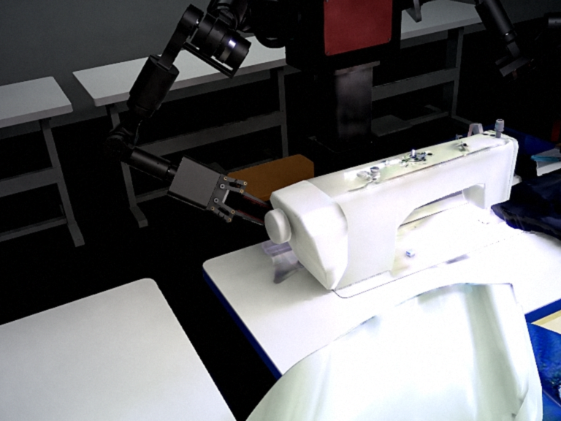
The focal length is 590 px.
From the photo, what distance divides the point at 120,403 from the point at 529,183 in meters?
1.188

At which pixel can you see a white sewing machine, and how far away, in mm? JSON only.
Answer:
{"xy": [341, 238], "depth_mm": 1181}

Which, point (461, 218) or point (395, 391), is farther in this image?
point (461, 218)

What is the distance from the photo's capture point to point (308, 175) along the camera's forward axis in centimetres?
250.6

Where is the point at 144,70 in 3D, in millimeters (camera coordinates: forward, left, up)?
(1216, 285, 292)

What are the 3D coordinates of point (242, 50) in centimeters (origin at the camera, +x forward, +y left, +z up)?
(119.1, 7.7, 32.5)

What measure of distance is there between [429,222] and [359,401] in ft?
2.774

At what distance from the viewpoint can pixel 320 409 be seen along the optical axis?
2.550ft

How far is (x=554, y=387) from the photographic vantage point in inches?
39.33

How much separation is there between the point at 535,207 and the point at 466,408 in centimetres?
83.1

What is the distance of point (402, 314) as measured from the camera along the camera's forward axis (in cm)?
88.4

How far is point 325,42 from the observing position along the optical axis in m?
1.702

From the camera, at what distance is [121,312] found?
129.7cm

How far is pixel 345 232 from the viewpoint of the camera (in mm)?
1178

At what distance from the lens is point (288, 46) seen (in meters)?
1.814

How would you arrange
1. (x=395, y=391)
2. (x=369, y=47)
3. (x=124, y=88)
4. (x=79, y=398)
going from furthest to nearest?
(x=124, y=88) > (x=369, y=47) > (x=79, y=398) > (x=395, y=391)

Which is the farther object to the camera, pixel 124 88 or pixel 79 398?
pixel 124 88

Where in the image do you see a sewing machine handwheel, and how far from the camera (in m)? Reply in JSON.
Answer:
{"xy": [283, 230], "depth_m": 1.195}

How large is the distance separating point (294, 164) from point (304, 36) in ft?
3.109
